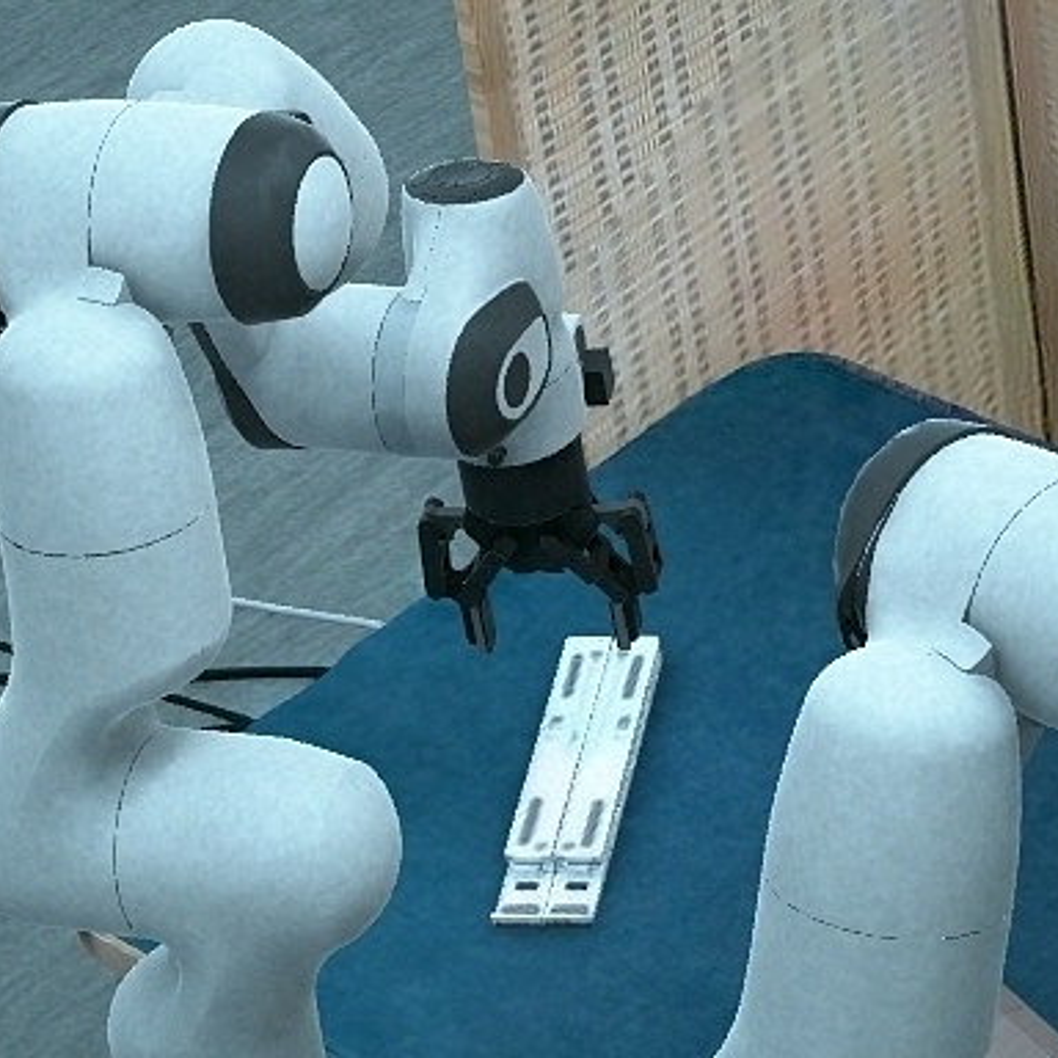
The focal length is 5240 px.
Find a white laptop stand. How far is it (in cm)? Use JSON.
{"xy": [596, 728], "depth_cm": 326.2}
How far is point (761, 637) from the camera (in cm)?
333.2
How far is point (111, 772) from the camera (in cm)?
266.3
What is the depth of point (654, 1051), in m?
3.031
